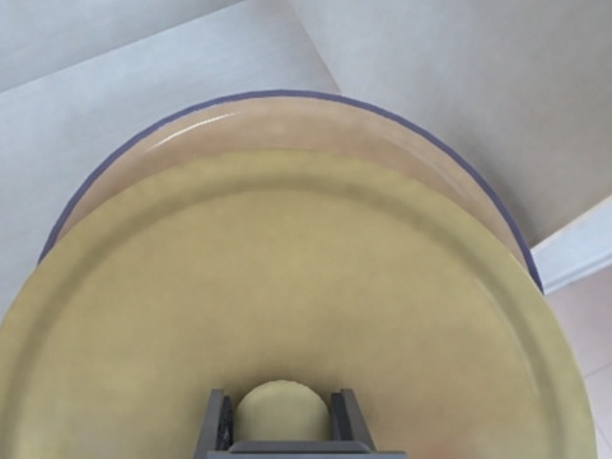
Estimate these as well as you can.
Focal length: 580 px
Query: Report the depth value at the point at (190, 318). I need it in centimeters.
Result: 20.5 centimeters
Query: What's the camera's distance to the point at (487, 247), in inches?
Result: 9.2 inches
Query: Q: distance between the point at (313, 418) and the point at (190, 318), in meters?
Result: 0.059 meters
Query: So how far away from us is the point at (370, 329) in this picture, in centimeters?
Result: 20.8 centimeters
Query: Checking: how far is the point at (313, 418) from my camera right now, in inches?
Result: 6.9 inches
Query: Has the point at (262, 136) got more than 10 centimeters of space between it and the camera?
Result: yep
